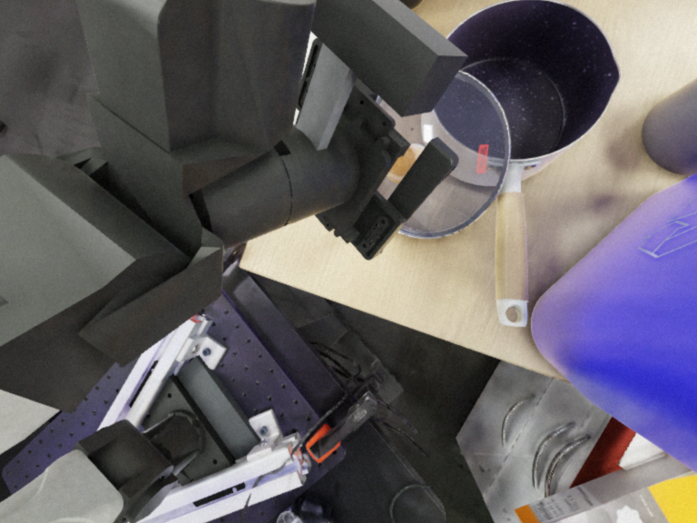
Along the camera's viewing axis, the dark grey cup at 691,113 is 0.316 meters out.
The vector from the dark grey cup at 691,113 to the point at 74,379 has a length of 0.497 meters.
Measured from the camera, the closer of the small black box at 324,522 and the point at 596,311 is the point at 596,311.
From where the picture was taken, the point at 191,47 is about 0.085 meters away.
Relative to the camera, the point at 497,102 sits at a depth of 0.281 meters.
The z-distance from the camera to the point at 35,261 is 0.087 meters.
The camera is separated from the point at 225,242 by 0.150 meters.
